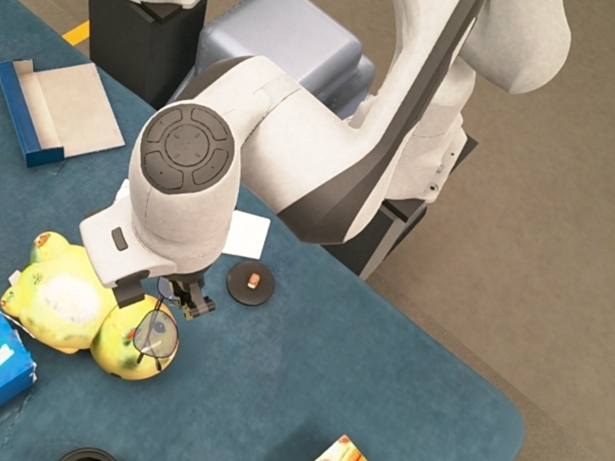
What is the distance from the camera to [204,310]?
778 mm

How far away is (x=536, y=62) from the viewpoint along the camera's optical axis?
0.853 metres

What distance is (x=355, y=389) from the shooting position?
101.3 centimetres

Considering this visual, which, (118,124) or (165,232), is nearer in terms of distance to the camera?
(165,232)

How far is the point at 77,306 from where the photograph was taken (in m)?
0.885

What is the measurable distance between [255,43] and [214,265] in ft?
1.260

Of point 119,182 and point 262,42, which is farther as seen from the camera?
point 262,42

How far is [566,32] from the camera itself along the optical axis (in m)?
0.862

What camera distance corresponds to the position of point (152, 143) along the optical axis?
1.861 feet

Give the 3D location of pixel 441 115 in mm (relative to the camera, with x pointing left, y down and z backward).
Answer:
(-174, -149, -1016)

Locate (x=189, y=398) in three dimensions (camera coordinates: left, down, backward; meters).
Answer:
(0.144, 0.206, -0.958)

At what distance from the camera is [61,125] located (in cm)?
110.5

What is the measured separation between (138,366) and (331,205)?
39.4 cm

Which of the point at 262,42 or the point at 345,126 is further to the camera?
the point at 262,42

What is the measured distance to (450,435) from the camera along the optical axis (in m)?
1.011

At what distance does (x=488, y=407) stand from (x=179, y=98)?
632mm

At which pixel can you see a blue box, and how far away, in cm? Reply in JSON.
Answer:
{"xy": [62, 115], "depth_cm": 111.4}

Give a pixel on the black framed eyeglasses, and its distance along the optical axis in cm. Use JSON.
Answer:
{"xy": [164, 335], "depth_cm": 84.5}

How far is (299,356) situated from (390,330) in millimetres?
135
